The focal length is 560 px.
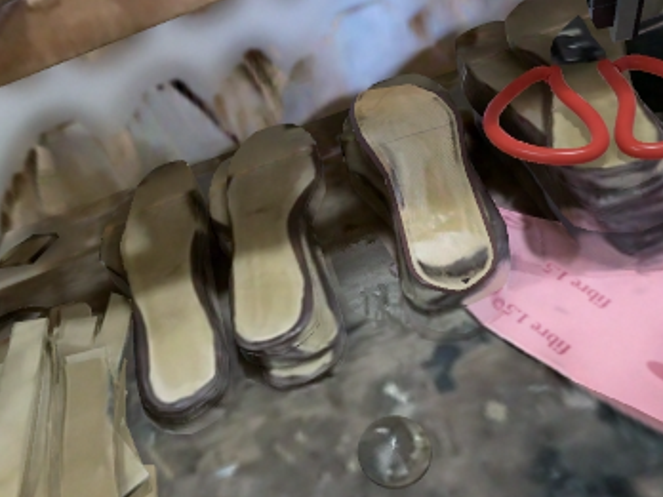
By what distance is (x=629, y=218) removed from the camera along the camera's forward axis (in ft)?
1.013

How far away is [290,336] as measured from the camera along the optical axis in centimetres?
33.2

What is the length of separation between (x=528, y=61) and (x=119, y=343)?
344mm

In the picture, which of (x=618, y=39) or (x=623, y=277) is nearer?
(x=618, y=39)

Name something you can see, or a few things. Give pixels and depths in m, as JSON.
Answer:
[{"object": "pink printed sheet", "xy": [597, 320], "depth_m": 0.323}]

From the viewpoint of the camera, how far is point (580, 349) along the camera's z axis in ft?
1.033

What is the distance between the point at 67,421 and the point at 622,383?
0.294 m

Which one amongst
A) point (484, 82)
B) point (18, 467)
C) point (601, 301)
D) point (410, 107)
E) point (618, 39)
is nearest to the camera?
point (618, 39)

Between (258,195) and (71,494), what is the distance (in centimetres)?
23.9

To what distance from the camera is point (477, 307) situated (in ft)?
1.087

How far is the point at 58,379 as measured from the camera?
1.150 feet

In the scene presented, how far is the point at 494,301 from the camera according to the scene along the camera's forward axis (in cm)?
33.8

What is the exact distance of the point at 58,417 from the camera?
1.059 ft

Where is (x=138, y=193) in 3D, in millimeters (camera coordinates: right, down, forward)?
(-176, -51, 489)

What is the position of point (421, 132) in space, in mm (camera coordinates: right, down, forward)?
(65, -86, 409)

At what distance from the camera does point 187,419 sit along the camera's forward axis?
0.330 m

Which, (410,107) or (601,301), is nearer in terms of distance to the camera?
(601,301)

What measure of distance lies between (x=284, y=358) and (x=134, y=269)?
0.492 feet
